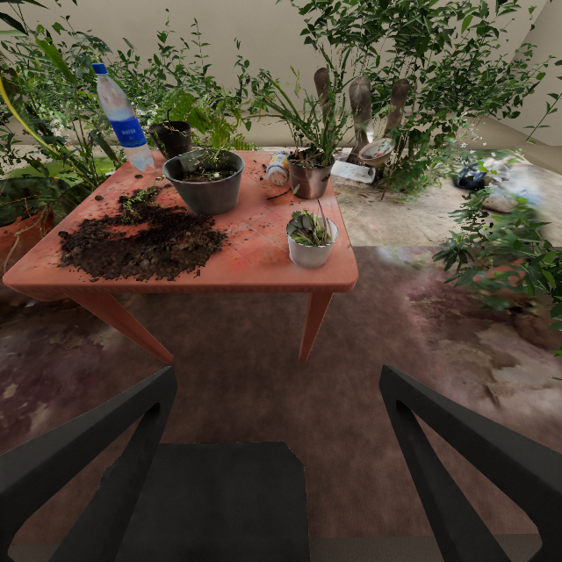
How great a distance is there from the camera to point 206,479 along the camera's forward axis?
2.051 feet

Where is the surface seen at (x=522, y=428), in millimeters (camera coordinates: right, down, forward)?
(1053, 640, 917)

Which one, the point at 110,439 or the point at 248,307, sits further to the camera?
the point at 248,307

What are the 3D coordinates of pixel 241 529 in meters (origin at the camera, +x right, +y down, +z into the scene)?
(-0.107, 0.667, 0.564)

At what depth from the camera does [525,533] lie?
2.382 ft

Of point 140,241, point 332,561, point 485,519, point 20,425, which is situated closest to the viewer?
point 140,241

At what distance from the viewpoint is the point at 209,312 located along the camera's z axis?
1.256 metres

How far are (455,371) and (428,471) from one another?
4.375 feet

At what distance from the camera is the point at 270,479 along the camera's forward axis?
62.7cm

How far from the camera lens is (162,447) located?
2.197 ft

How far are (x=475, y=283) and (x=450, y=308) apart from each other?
0.341 m

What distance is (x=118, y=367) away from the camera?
3.415 ft

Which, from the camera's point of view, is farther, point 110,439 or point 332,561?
point 332,561

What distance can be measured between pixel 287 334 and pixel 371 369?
455 mm

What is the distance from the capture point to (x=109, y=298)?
2.177 feet

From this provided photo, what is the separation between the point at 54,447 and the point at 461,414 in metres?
0.108

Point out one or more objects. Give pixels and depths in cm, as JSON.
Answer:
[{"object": "clear plastic bottle", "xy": [119, 123], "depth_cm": 67.7}, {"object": "grey plant pot", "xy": [195, 194], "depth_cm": 56.2}]

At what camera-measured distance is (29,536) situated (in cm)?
71.0
